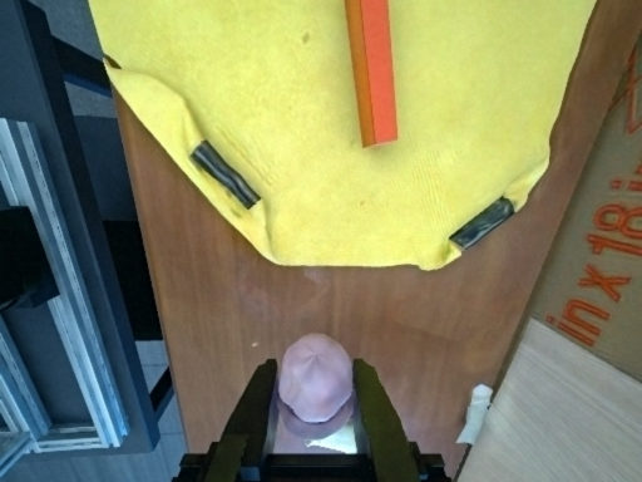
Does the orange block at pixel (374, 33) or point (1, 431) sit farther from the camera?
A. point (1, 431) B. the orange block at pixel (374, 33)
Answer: A
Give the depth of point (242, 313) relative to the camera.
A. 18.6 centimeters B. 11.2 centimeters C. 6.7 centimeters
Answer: A
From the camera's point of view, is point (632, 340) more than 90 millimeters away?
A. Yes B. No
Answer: A
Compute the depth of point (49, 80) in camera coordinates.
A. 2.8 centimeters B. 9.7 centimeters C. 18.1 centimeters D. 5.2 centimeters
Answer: C
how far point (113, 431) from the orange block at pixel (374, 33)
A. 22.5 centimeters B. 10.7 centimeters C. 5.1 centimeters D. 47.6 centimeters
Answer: D
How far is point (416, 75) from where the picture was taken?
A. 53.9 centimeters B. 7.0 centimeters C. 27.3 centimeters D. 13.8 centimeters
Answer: D
